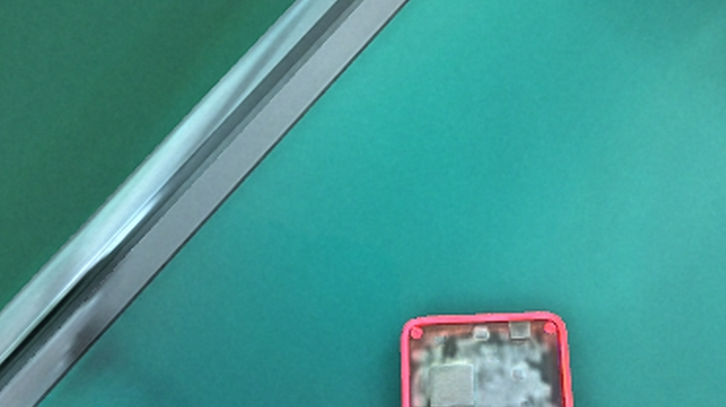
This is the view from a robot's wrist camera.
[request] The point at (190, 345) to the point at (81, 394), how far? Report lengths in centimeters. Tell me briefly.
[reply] Measured point to point, the point at (190, 345) and the point at (81, 394) are 4.8 centimeters apart.
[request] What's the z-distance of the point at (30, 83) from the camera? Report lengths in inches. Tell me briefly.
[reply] The depth of the point at (30, 83) is 11.4 inches.
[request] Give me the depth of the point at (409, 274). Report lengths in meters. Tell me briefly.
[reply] Relative to the camera, the point at (409, 274) sits at a depth of 0.218 meters.
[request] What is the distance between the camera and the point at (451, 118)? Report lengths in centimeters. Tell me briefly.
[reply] In camera coordinates, the point at (451, 118) has a depth of 23.4 centimeters.
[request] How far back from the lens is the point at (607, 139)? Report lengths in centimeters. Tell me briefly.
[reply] In this image, the depth of the point at (607, 139) is roughly 21.8 centimeters.
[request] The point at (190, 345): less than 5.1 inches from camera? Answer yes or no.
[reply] No.
